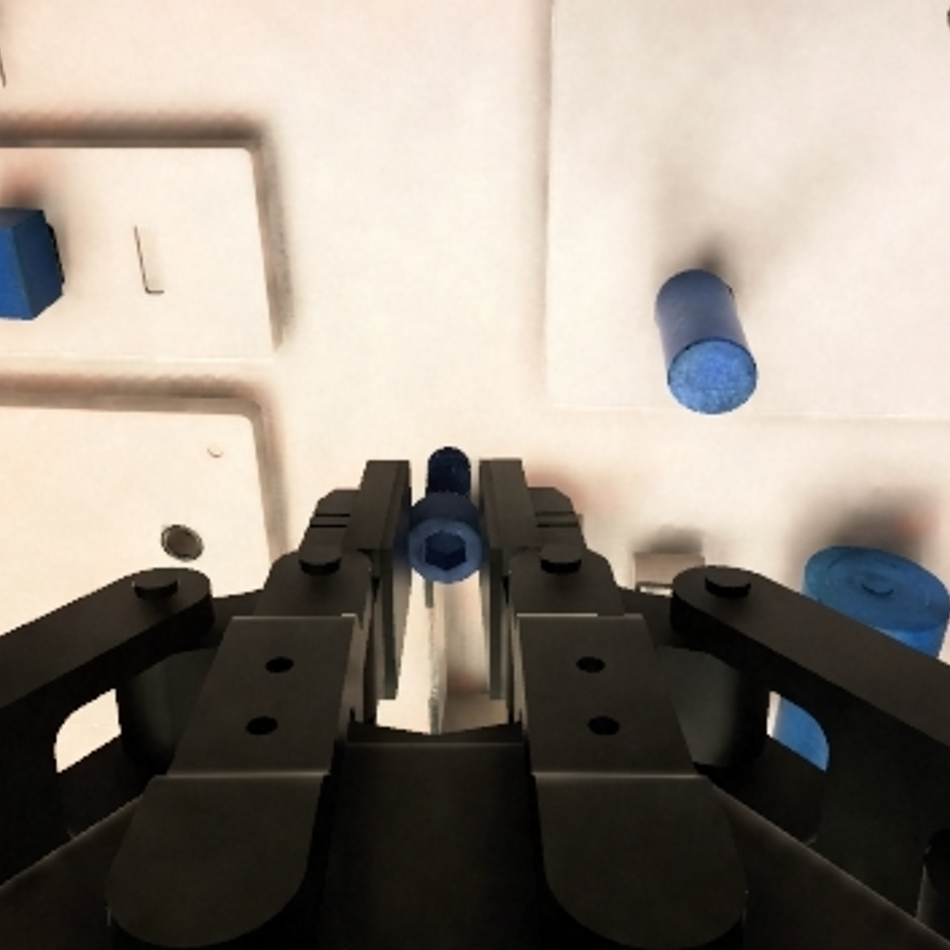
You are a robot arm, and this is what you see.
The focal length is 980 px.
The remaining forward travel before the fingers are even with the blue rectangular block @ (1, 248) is 0.068 m.
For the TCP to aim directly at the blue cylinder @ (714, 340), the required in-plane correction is 0.048 m to the right and 0.025 m up.
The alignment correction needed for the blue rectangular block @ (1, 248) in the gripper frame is 0.097 m to the left and 0.035 m up.
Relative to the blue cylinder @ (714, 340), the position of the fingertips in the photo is lower.
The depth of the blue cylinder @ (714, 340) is 0.175 m.
